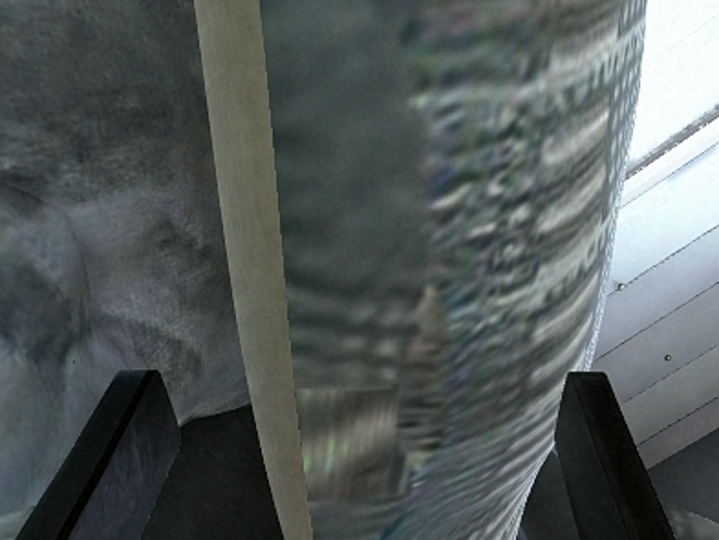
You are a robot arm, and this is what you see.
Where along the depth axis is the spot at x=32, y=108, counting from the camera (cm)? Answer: It's 12.0 centimeters away.
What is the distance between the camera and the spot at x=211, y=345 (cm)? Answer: That's 20.7 centimeters.
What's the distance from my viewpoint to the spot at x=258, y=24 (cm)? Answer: Around 6.0 centimeters.
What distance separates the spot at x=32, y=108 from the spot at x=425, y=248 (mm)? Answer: roughly 98 millimeters
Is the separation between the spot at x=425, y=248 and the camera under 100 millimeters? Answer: yes
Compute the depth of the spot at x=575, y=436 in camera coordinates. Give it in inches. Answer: Estimated at 3.7 inches.
